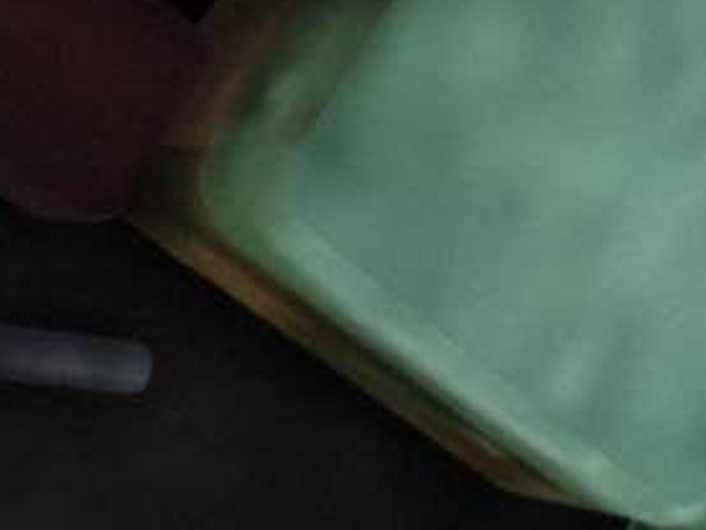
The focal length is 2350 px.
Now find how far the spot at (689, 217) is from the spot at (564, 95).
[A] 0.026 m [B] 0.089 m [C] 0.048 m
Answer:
[A]
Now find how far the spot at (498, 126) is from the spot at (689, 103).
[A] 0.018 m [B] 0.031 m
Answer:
[B]
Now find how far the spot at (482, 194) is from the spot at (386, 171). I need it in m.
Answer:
0.014 m
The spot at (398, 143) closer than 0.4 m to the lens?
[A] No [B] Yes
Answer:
[B]
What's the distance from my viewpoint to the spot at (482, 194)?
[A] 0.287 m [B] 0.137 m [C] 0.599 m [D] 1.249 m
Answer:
[A]
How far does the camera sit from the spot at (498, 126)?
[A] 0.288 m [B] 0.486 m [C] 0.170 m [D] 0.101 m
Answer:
[A]
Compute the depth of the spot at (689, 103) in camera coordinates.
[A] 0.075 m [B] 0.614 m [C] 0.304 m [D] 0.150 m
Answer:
[C]
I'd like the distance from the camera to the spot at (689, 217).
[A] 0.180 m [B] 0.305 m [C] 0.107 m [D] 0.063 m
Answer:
[B]
